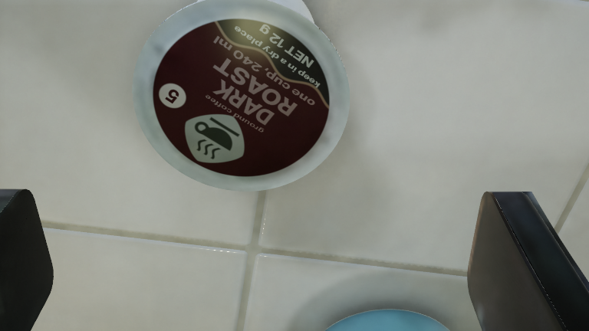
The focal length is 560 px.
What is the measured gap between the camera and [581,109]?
183 mm

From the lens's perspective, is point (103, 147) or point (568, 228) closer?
point (103, 147)

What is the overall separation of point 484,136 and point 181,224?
0.369 feet

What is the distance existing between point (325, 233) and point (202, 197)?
4.8cm

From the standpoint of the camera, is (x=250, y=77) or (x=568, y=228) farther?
(x=568, y=228)

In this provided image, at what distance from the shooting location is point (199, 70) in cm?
12.5

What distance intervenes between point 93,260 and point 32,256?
13.2 centimetres

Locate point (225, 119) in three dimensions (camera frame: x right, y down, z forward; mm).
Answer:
(-16, -11, 131)

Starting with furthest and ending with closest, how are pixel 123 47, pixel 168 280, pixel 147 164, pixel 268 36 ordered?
pixel 168 280, pixel 147 164, pixel 123 47, pixel 268 36

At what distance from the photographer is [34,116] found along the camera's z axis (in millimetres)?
183

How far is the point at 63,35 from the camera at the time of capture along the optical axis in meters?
0.168

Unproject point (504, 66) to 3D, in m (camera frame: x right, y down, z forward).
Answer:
(0.065, -0.031, 0.174)

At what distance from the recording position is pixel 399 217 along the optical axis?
0.207 m

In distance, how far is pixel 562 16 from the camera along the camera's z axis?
0.166 m

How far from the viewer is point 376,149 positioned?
191 millimetres

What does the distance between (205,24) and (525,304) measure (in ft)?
0.273

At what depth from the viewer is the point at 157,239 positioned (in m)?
0.213
